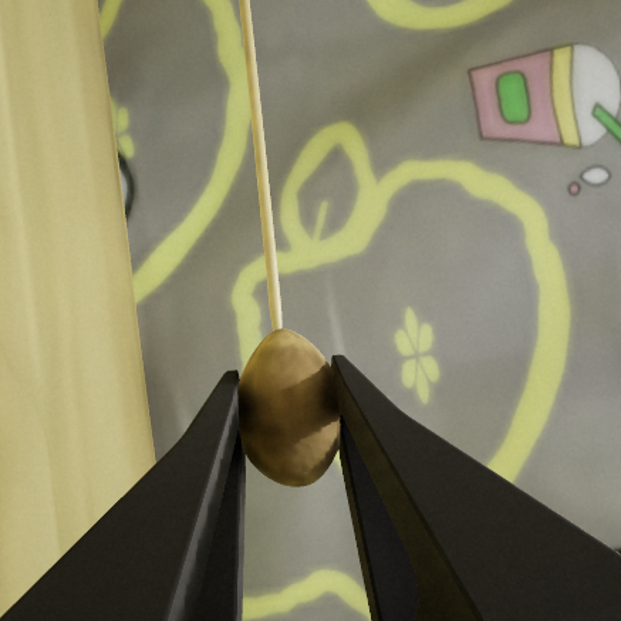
Query: Is the point at [311, 363] or the thin wooden skewer at [256, 139] the nearer one?
Result: the point at [311, 363]
Query: As seen in the photo, which lies farther from the camera: the point at [279, 306] or the point at [493, 556]?
Result: the point at [279, 306]
Query: Along the viewing direction, how far away is the point at [23, 16]? Round it.
Result: 21 cm
Query: Which is nearer to us in this shot, the point at [40, 397] or the point at [101, 465]?
Result: the point at [40, 397]
